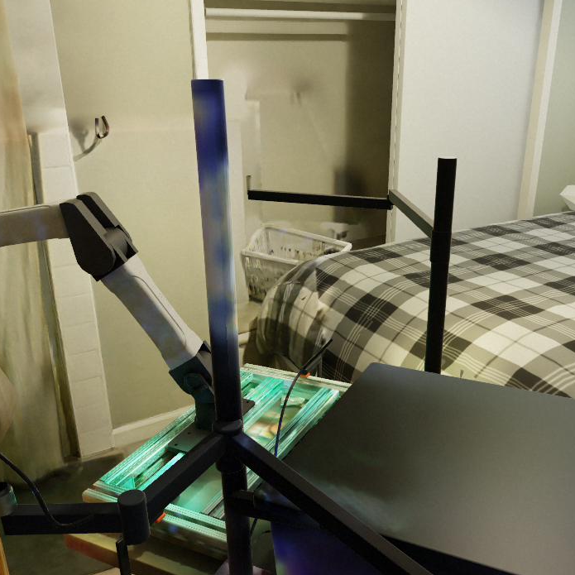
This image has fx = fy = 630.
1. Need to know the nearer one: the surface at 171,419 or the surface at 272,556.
The surface at 272,556
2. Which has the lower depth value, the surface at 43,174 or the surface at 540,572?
The surface at 540,572
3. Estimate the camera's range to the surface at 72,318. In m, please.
Approximately 2.26 m
